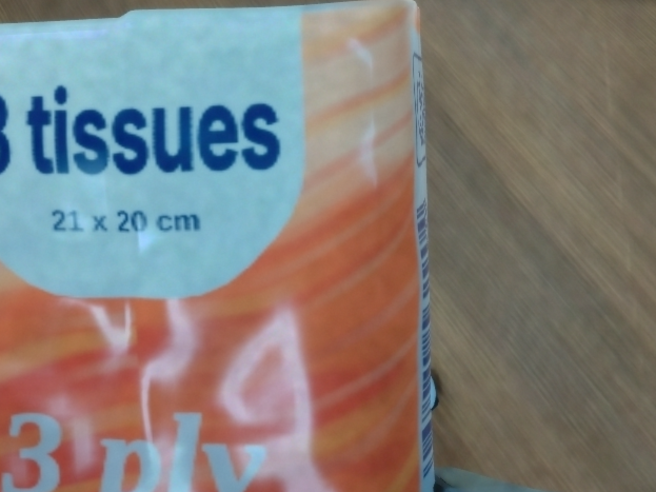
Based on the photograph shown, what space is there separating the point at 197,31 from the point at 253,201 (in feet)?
0.052

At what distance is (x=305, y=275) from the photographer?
0.088 meters

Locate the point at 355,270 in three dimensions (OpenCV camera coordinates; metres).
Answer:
(0.002, 0.002, 0.088)

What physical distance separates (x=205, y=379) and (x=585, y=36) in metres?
0.277

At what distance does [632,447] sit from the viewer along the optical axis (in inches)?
13.72

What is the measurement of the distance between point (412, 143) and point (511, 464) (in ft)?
1.042

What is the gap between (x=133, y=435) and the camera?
3.66 inches

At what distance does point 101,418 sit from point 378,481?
0.086 ft

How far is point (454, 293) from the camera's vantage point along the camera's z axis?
39.5 centimetres

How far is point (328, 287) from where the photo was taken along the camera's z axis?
88mm

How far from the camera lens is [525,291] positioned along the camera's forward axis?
1.216 feet

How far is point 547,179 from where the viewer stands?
0.357 metres

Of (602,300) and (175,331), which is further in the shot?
(602,300)

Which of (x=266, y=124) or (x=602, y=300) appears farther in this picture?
(x=602, y=300)

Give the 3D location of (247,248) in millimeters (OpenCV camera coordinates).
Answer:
(-7, 0, 89)

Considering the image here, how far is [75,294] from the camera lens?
0.299 ft

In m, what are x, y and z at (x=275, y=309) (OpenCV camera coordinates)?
(-0.005, 0.006, 0.089)

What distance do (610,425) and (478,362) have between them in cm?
5.7

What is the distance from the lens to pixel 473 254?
385mm
